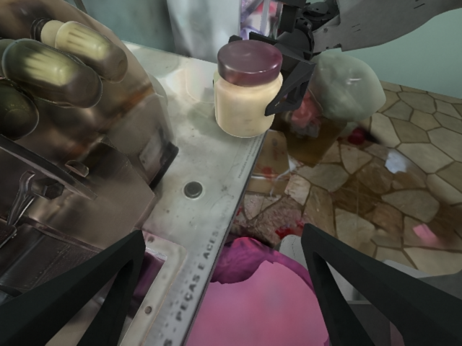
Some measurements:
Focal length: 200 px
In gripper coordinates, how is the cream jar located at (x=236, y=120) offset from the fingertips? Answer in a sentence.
To land the fingertips on the cream jar located at (x=236, y=120), translate the gripper 0.018 meters right, 0.024 meters up and 0.190 meters forward.
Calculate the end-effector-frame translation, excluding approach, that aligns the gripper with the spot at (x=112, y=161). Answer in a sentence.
Before approaching the spot at (x=112, y=161), the arm must first move 0.091 meters left and 0.016 meters up.
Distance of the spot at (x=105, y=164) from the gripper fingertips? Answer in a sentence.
The gap between the jaw tips and the spot at (x=105, y=164) is about 0.116 meters.
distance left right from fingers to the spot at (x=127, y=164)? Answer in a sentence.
To be in line with the spot at (x=127, y=164), the fingertips should slide 0.086 meters left.
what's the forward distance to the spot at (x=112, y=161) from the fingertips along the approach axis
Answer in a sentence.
The approach-axis offset between the TCP and the spot at (x=112, y=161) is 0.070 meters.
